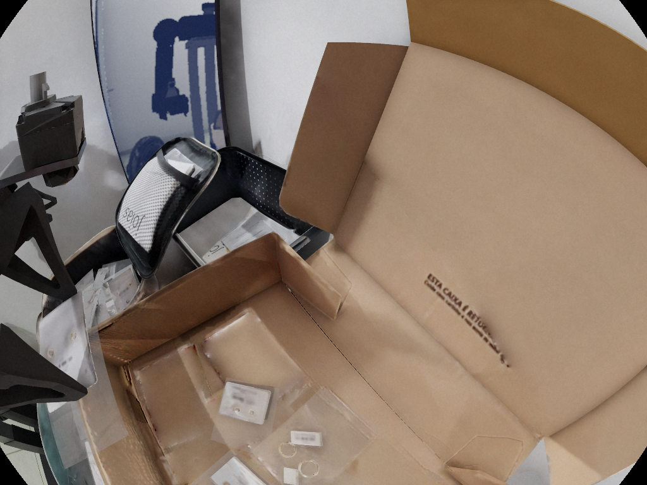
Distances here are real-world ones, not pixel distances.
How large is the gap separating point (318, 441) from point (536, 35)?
0.307m

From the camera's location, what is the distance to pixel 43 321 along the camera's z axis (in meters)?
0.113

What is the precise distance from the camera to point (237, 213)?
482 millimetres

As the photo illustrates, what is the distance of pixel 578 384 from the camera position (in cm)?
11.0

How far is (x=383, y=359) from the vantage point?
208 mm

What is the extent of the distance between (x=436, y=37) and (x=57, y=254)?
1.021 feet

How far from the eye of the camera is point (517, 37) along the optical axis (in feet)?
0.301

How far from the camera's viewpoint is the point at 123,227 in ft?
1.136

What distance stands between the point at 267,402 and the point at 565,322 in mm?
232

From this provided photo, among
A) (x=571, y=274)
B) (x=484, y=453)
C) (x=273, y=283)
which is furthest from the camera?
(x=273, y=283)

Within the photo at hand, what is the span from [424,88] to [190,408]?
1.063 feet

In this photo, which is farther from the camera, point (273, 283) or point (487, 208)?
point (273, 283)

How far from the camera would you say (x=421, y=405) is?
0.589 ft

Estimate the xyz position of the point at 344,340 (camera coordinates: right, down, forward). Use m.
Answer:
(0.019, 0.087, 0.224)

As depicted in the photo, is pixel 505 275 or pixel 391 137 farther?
pixel 391 137

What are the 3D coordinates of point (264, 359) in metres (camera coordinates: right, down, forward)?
(-0.052, 0.102, 0.211)

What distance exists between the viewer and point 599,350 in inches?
3.92

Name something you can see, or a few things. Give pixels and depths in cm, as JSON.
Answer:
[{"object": "container", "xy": [176, 187], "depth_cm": 30.1}, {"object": "small packet", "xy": [253, 432], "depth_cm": 16.3}]
